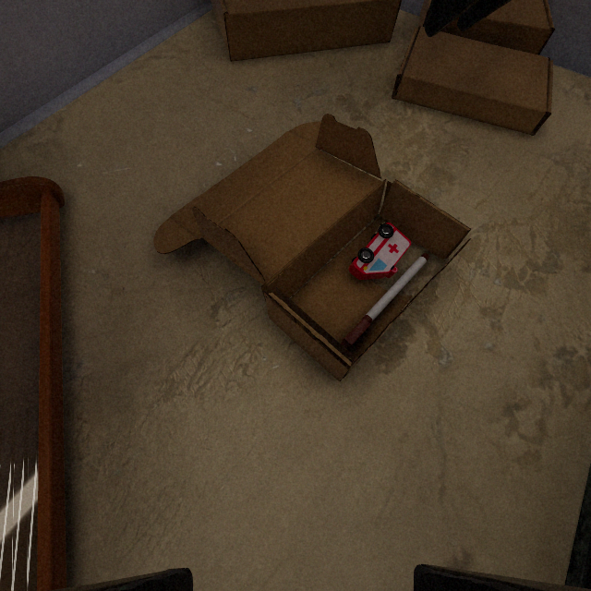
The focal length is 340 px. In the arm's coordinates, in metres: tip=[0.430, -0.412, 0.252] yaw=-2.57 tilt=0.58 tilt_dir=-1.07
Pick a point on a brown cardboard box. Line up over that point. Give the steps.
Brown cardboard box: pixel (295, 220)
Where the gripper would land: (285, 486)
Error right in the image ~ 0.006 m
Error up in the image ~ 0.231 m
Image right, in the arm's axes = (cos(yaw), sin(yaw)) = (cos(-2.57), sin(-2.57)) = (-0.841, -0.541)
Image up, in the arm's axes = (-sin(yaw), cos(yaw)) = (0.541, -0.841)
Move = error right * image right + error up * image up = 0.006 * (-0.841, -0.541) + 0.231 * (0.541, -0.841) = (0.120, -0.198) m
New position = tip + move = (0.430, -0.412) + (0.120, -0.198) = (0.550, -0.610) m
Distance to move = sqrt(0.120**2 + (-0.198)**2) = 0.232 m
Already lined up (within 0.02 m)? 0.232 >= 0.02, so no
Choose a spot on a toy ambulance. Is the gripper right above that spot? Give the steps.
Toy ambulance: pixel (378, 265)
Where the gripper would land: (285, 486)
Error right in the image ~ 0.091 m
Error up in the image ~ 0.195 m
Image right, in the arm's axes = (cos(yaw), sin(yaw)) = (cos(-2.57), sin(-2.57)) = (-0.841, -0.541)
Image up, in the arm's axes = (-sin(yaw), cos(yaw)) = (0.541, -0.841)
Move = error right * image right + error up * image up = 0.091 * (-0.841, -0.541) + 0.195 * (0.541, -0.841) = (0.029, -0.213) m
New position = tip + move = (0.430, -0.412) + (0.029, -0.213) = (0.459, -0.625) m
Distance to move = sqrt(0.029**2 + (-0.213)**2) = 0.215 m
Lined up (within 0.02 m)? 0.215 >= 0.02, so no
